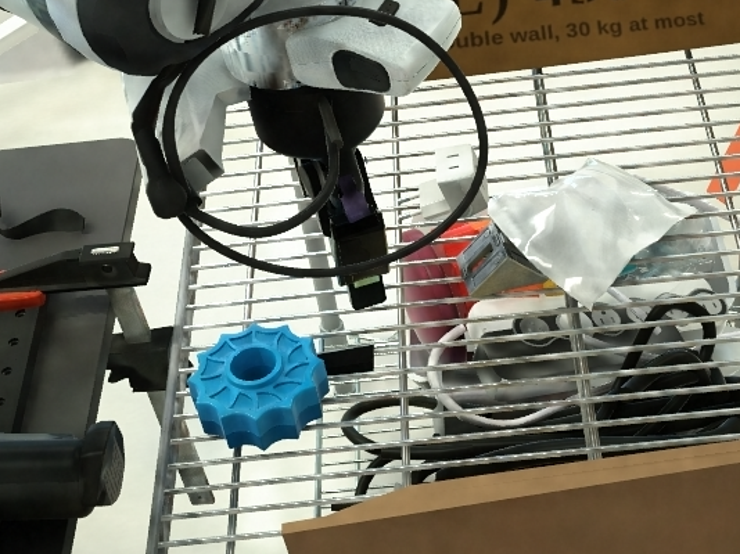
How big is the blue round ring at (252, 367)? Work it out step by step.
True size ≈ 8.2 cm
Opposite edges: (195, 409), (324, 363)
Size in the image = √((324 − 195)² + (409 − 363)²) = 137 px
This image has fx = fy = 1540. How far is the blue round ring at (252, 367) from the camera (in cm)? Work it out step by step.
Depth = focal length × true size ÷ size in the image = 1540 × 8.2 ÷ 137 = 92.2 cm
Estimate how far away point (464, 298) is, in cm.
102.0
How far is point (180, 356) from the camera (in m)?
1.024
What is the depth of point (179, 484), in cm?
185.1
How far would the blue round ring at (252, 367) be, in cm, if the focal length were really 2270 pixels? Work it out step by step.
Depth = focal length × true size ÷ size in the image = 2270 × 8.2 ÷ 137 = 135.9 cm
